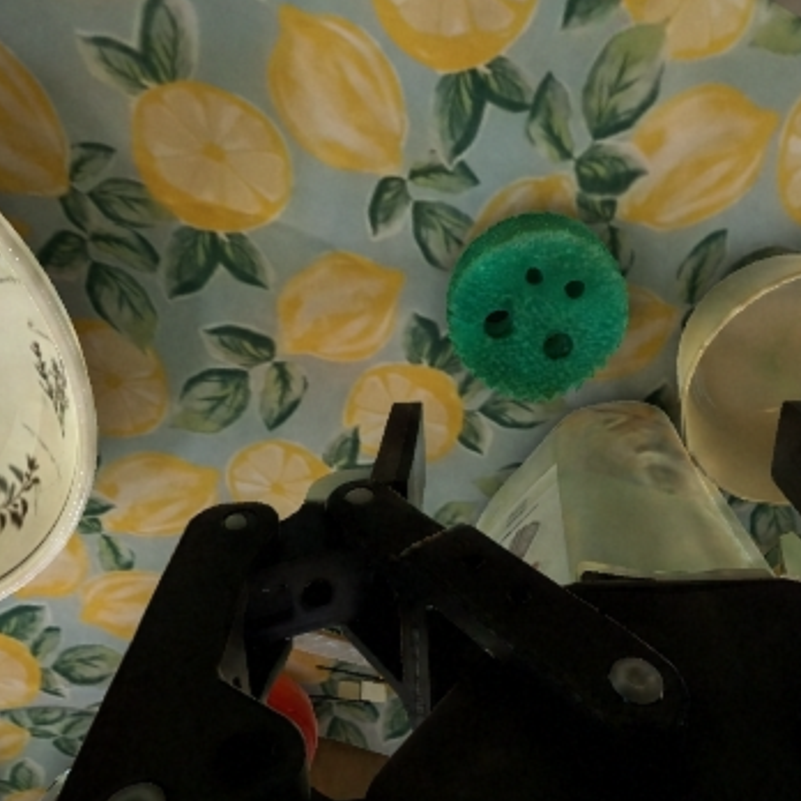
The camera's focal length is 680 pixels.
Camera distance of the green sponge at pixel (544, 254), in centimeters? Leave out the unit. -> 34.1
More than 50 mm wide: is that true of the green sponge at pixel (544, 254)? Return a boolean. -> true
